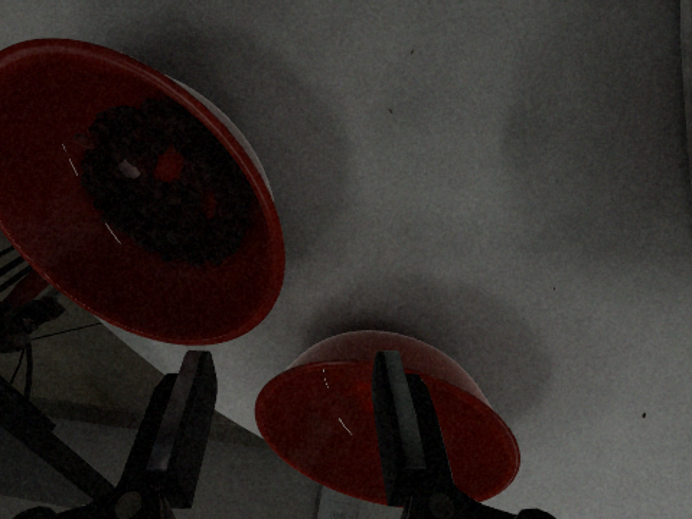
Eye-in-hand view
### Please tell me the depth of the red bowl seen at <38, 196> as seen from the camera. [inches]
7.9 in from the camera.

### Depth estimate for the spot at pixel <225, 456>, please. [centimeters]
The depth is 175.7 cm.

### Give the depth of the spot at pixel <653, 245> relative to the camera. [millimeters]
Looks like 201 mm.

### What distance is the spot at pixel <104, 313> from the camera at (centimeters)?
Looks like 22.2 cm.

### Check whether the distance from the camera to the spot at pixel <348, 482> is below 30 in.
yes

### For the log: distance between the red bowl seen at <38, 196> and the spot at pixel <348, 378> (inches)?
Best guess: 9.2 in.

